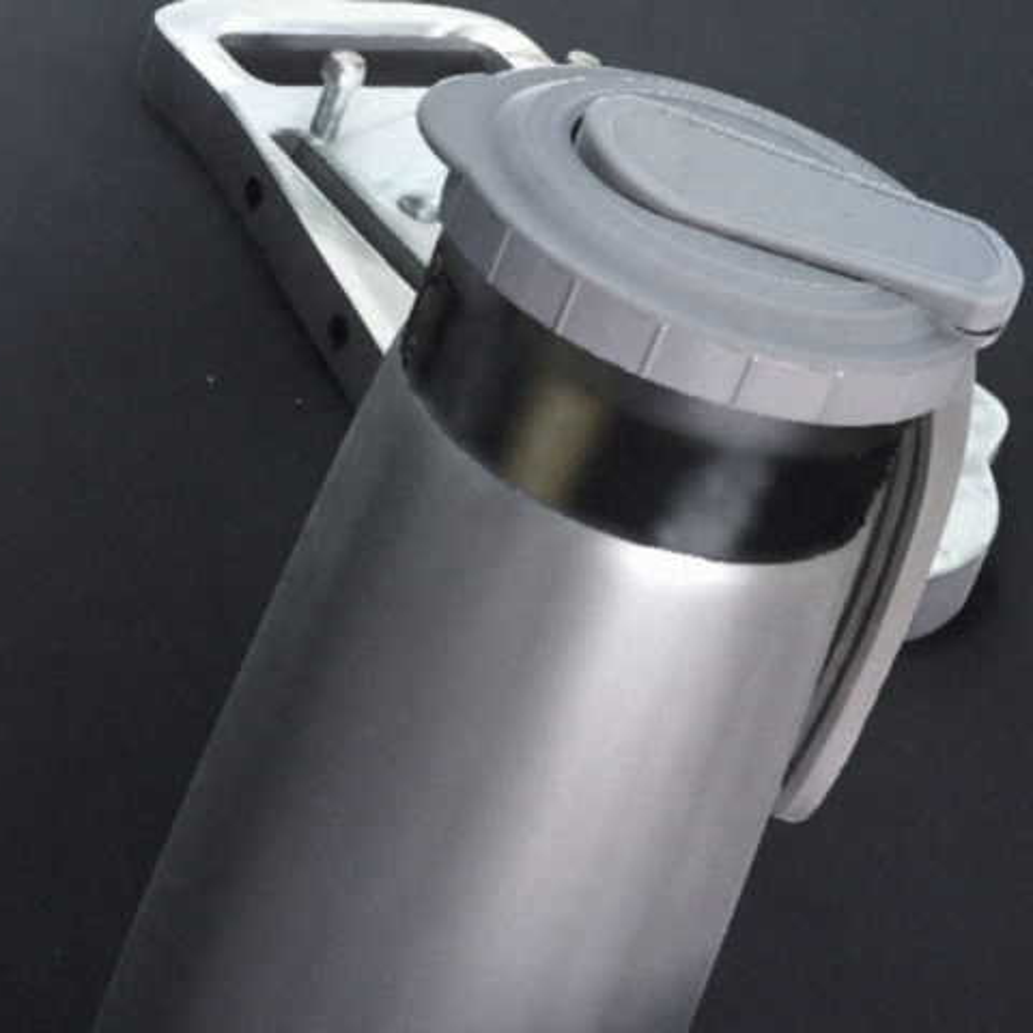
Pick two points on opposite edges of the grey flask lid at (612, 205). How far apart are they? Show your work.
Actual size ~ 9.0 cm
Edges: (417, 124), (974, 356)
Size in pixels = sqrt((974 - 417)**2 + (356 - 124)**2) = 603 px
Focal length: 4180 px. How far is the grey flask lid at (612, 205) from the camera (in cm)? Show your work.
Distance = focal length * actual size / size in pixels = 4180 * 9.0 / 603 = 62.4 cm
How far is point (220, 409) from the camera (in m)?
1.017
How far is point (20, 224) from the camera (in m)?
1.064
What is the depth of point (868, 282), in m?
0.620
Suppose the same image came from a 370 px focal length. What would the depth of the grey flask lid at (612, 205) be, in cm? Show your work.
Distance = focal length * actual size / size in pixels = 370 * 9.0 / 603 = 5.5 cm
